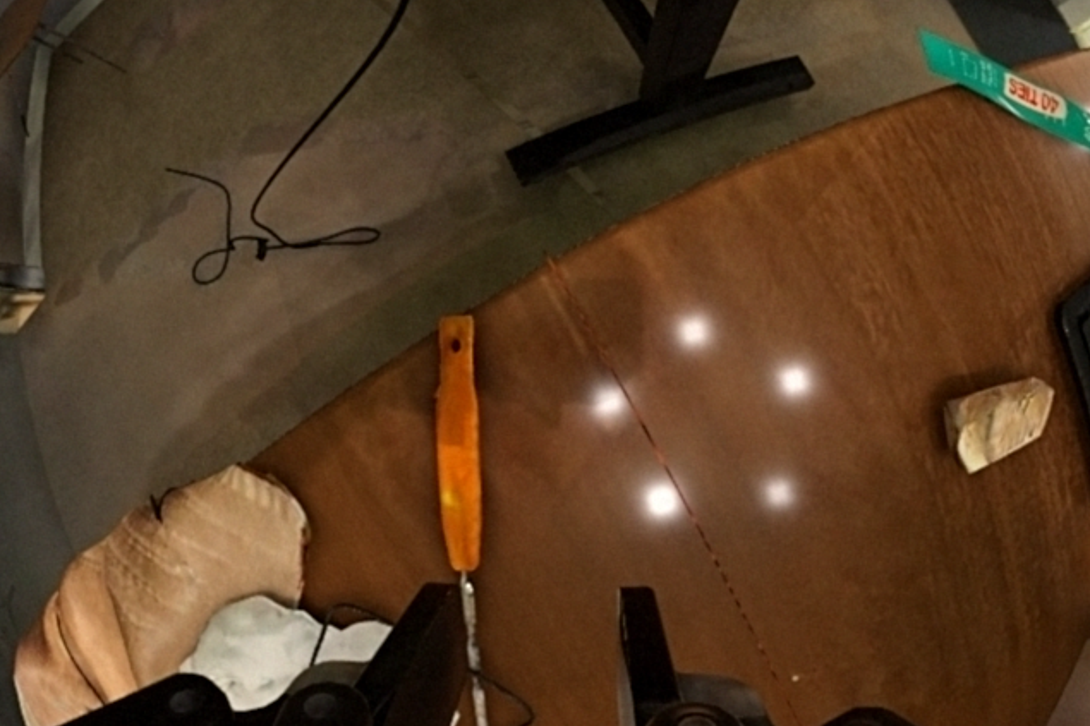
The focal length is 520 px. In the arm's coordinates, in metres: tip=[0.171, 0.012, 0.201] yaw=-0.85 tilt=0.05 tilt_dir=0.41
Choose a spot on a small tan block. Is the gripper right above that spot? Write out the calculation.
Small tan block: at (999, 421)
Spot straight below the gripper: (563, 488)
Offset right in the image: about 0.200 m
Offset up in the image: about 0.031 m
Image right, in the arm's axes = (cos(yaw), sin(yaw)) = (cos(-0.85), sin(-0.85)) = (0.660, -0.751)
Image up, in the arm's axes = (-sin(yaw), cos(yaw)) = (0.751, 0.660)
Move = offset right * image right + offset up * image up = 0.200 * (0.660, -0.751) + 0.031 * (0.751, 0.660) = (0.155, -0.130) m
Target = tip + move = (0.171, 0.012) + (0.155, -0.130) = (0.326, -0.118) m
Distance to move = sqrt(0.155^2 + (-0.130)^2) = 0.202 m
Lined up (within 0.02 m)? 0.202 >= 0.02, so no
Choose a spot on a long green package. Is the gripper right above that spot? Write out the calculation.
Long green package: at (981, 74)
Spot straight below the gripper: (563, 488)
Offset right in the image: about 0.233 m
Offset up in the image: about 0.228 m
Image right, in the arm's axes = (cos(yaw), sin(yaw)) = (cos(-0.85), sin(-0.85)) = (0.660, -0.751)
Image up, in the arm's axes = (-sin(yaw), cos(yaw)) = (0.751, 0.660)
Move = offset right * image right + offset up * image up = 0.233 * (0.660, -0.751) + 0.228 * (0.751, 0.660) = (0.325, -0.025) m
Target = tip + move = (0.171, 0.012) + (0.325, -0.025) = (0.496, -0.013) m
Distance to move = sqrt(0.325^2 + (-0.025)^2) = 0.326 m
Lined up (within 0.02 m)? 0.326 >= 0.02, so no
